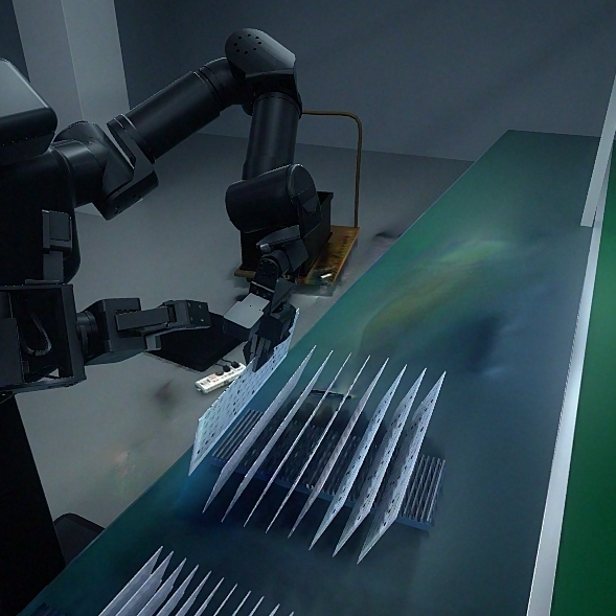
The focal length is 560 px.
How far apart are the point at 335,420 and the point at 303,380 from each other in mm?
155

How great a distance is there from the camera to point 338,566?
0.838 metres

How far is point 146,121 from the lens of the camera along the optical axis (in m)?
0.895

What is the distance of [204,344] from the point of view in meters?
2.724

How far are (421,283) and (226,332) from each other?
1.004 m

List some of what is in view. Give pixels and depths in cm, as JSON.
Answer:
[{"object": "white circuit board", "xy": [204, 437], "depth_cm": 87.9}]

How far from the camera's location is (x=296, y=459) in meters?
1.014

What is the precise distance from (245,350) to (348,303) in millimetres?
667

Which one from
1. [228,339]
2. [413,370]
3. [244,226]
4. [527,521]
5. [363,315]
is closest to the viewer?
[244,226]

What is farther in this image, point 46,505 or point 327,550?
point 46,505

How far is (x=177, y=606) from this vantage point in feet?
2.570

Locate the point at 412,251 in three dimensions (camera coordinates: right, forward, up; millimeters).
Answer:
(357, 1921, 193)

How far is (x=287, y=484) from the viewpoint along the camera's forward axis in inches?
38.25

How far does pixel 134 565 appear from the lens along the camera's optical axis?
0.841 m

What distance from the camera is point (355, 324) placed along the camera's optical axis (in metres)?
1.478

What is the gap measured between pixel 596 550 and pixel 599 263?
1.227 meters

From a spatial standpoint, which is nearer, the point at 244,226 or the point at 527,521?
the point at 244,226

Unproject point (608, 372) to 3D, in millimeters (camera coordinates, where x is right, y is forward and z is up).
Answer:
(693, 1299, -150)
